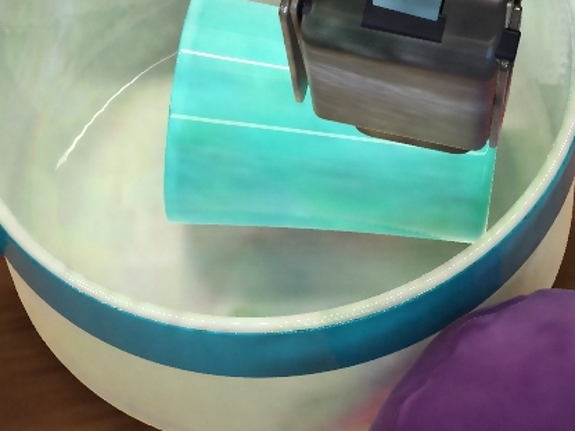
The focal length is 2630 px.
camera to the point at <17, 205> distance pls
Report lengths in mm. Somewhere near 555 mm.
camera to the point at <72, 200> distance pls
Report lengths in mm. Somewhere near 563 mm.
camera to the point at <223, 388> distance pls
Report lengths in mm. Somewhere near 500 mm.
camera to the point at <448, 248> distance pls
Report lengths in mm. Somewhere near 550 mm.
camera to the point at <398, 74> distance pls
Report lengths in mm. Somewhere near 364 mm.
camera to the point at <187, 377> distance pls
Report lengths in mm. Somewhere near 500 mm.
